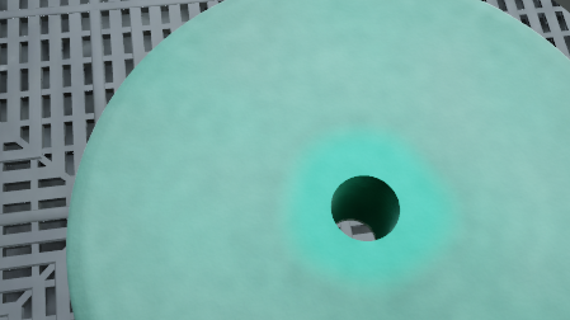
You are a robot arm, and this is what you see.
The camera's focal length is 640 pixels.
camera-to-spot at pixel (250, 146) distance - 0.111 m
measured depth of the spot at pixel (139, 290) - 0.102 m
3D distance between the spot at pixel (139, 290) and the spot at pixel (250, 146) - 0.030 m
